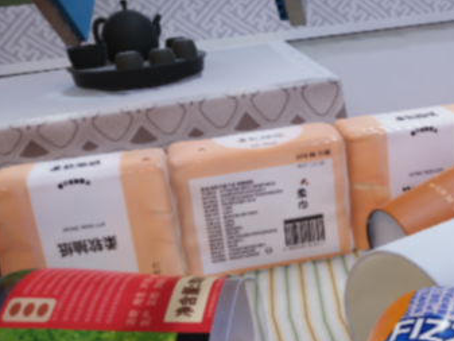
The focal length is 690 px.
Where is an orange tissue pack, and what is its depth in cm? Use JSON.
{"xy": [217, 204], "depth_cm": 44.8}
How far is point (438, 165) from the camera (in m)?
0.475
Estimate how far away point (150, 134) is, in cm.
111.6
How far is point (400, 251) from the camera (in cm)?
28.9
